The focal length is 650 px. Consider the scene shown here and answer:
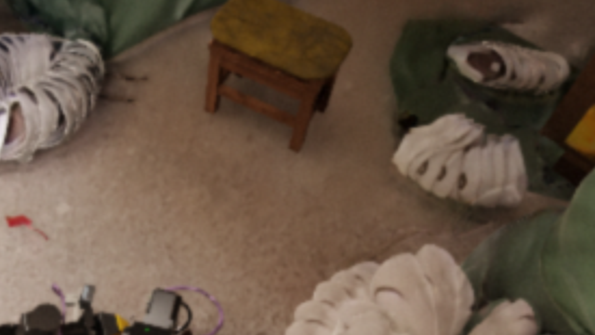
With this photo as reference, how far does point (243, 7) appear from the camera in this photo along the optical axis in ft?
5.672

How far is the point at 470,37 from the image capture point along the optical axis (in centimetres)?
226.9

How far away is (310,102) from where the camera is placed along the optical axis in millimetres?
1677

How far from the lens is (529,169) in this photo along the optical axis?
6.339 ft

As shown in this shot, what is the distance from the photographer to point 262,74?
1.683 m

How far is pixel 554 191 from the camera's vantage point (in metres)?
1.900

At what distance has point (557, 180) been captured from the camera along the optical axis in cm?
192.6

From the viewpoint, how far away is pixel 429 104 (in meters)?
2.030

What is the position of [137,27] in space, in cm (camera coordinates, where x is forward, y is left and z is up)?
(194.5, 49.2, 42.9)

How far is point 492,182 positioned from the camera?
1.752m
